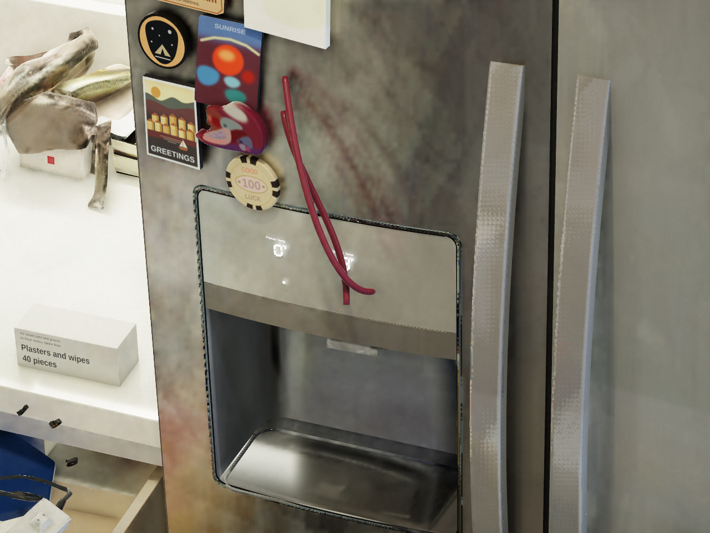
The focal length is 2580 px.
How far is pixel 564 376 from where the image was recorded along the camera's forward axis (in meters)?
2.515

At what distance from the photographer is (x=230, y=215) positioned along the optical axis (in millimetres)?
2637

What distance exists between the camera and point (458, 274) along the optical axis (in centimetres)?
256.6

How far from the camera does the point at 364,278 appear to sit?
260.8cm

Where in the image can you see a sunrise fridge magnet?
(223, 60)

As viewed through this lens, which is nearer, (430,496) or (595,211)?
(595,211)

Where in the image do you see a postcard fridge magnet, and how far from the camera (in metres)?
(167,103), 2.590 metres

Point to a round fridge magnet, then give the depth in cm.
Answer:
(172, 45), 254.7 cm

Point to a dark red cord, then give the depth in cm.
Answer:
(287, 125), 251.6 cm

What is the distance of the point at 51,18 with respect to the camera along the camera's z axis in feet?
11.504

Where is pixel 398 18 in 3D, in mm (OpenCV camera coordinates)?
(41, -234, 2433)

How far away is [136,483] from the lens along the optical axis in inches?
122.42

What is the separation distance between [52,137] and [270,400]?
606 mm

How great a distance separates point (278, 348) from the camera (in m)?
2.891

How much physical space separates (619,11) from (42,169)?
49.54 inches

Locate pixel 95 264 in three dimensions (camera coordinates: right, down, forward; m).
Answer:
(-0.326, -0.003, 3.234)

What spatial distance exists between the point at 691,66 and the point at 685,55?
12 millimetres

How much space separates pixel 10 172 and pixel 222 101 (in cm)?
92.7

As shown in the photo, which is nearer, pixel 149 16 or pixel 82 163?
pixel 149 16

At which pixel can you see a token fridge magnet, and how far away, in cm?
[253, 184], 258.9 cm

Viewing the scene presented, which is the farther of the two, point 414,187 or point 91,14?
point 91,14

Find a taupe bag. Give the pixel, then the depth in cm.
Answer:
(45, 122), 333.3 cm

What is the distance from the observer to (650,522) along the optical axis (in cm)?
263.5
